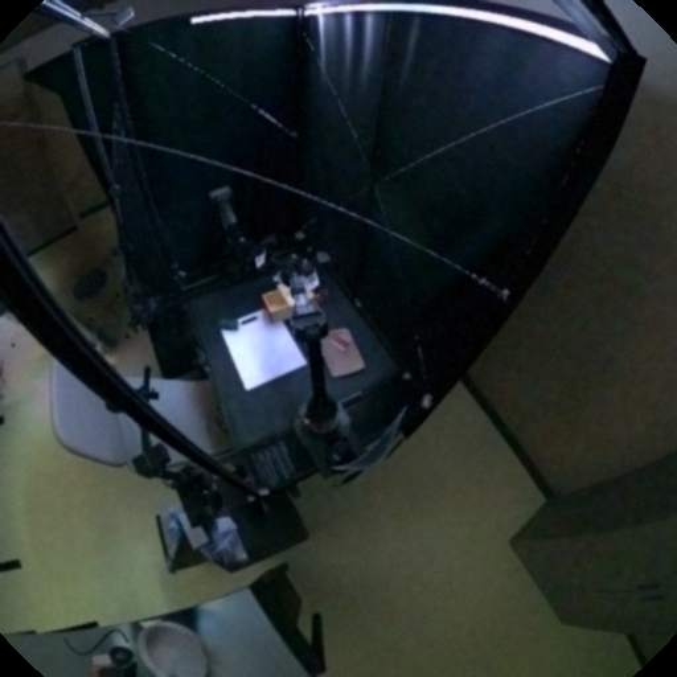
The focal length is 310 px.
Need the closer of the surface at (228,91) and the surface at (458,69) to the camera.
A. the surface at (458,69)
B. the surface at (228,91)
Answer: A.
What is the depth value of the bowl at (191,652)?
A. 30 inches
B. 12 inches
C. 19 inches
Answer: C.
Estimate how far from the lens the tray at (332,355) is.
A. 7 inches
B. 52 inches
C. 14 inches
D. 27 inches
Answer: B.
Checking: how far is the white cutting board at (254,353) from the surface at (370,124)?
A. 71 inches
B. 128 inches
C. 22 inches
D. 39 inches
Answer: D.
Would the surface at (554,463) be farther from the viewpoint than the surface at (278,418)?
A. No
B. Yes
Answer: B.
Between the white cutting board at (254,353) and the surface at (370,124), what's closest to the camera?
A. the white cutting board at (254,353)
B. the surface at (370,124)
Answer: B.
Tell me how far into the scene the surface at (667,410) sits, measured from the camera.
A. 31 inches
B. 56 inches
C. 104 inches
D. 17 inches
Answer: A.
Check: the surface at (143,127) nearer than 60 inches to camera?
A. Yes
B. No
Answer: A.
